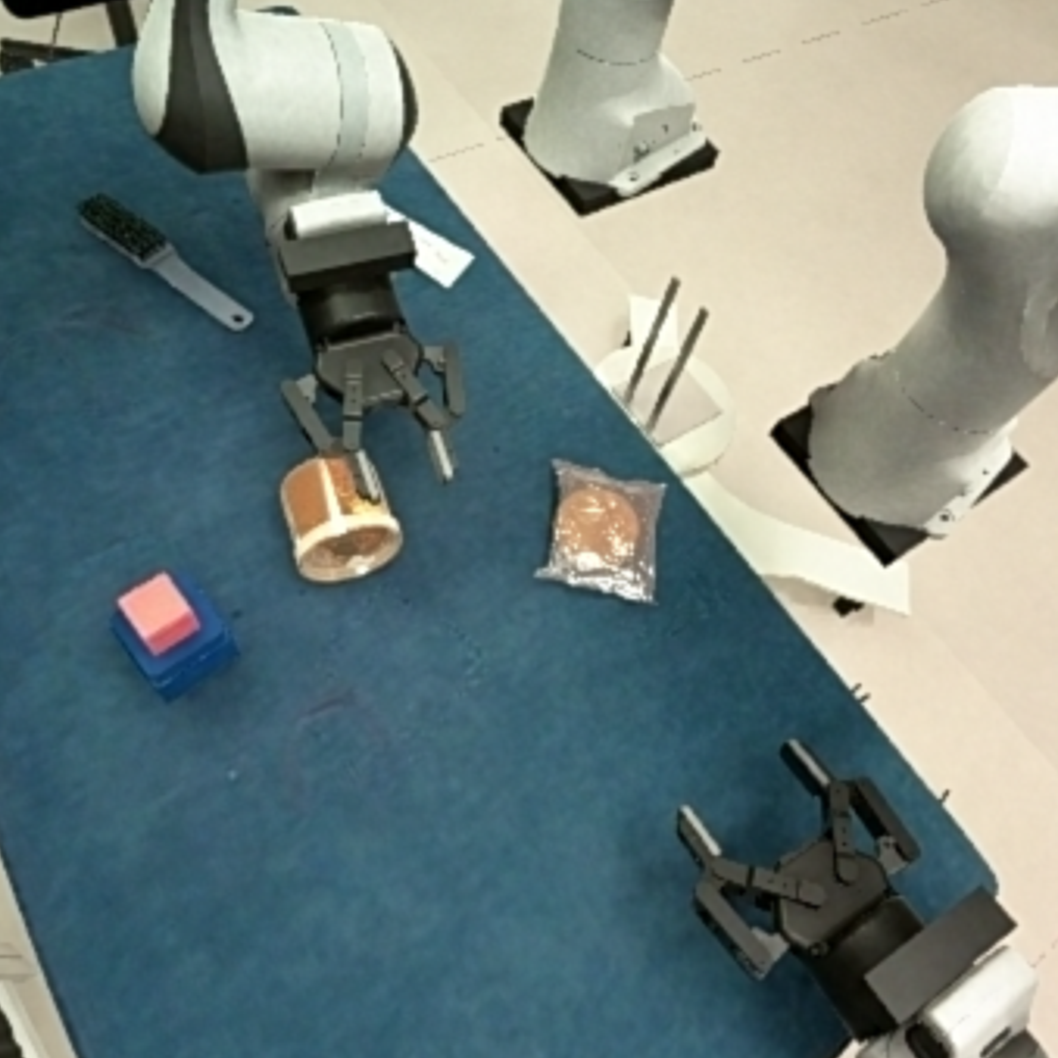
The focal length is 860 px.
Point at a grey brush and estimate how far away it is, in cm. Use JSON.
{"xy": [123, 226], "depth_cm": 83.2}
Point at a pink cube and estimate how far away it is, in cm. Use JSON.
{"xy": [154, 625], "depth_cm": 58.7}
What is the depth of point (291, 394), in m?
0.618
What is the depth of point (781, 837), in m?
0.671
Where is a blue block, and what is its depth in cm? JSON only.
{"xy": [195, 660], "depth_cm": 62.8}
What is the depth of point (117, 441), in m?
0.747
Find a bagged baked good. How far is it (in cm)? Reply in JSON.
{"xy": [591, 519], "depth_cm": 75.1}
